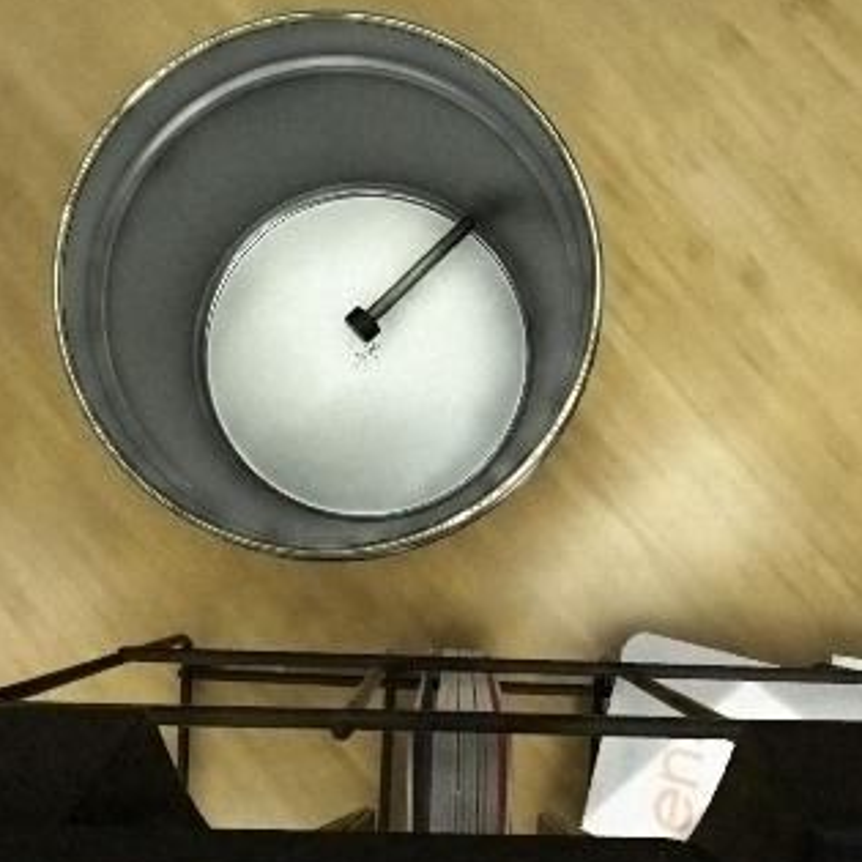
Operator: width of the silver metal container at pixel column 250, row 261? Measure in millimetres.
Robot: 116 mm
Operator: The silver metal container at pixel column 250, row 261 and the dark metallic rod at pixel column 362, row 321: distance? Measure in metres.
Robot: 0.04 m
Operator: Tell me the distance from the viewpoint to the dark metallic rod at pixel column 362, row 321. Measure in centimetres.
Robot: 19 cm
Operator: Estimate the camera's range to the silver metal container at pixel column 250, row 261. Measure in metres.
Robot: 0.20 m
